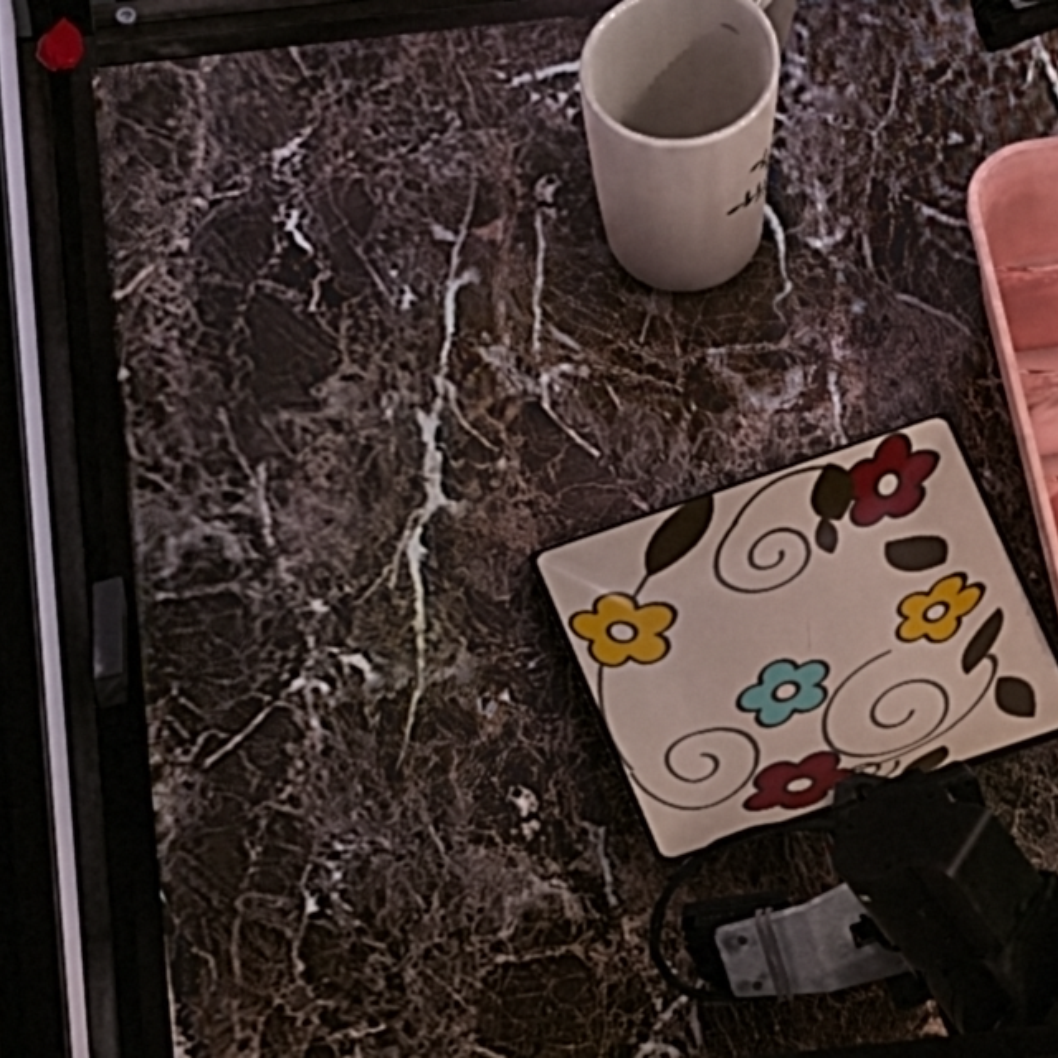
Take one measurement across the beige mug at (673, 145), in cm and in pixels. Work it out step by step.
Actual span ≈ 8.5 cm
Edge pixels: (588, 145), (770, 145)
Span in the image = 770 − 588 = 182 px
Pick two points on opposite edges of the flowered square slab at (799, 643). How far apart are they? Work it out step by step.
Actual span ≈ 20.6 cm
Edge pixels: (593, 714), (1021, 567)
Span in the image = √((1021 − 593)² + (714 − 567)²) = 453 px
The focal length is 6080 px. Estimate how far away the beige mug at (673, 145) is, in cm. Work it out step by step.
Distance = focal length × actual span / span in the image = 6080 × 8.5 / 182 = 284.0 cm
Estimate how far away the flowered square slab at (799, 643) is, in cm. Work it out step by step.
Distance = focal length × actual span / span in the image = 6080 × 20.6 / 453 = 276.5 cm
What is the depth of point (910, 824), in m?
2.507
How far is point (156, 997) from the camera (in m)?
2.761
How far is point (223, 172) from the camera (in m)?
2.984
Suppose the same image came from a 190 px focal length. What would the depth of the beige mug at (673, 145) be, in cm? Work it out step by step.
Distance = focal length × actual span / span in the image = 190 × 8.5 / 182 = 8.9 cm
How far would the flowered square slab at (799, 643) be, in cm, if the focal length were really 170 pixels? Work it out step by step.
Distance = focal length × actual span / span in the image = 170 × 20.6 / 453 = 7.7 cm
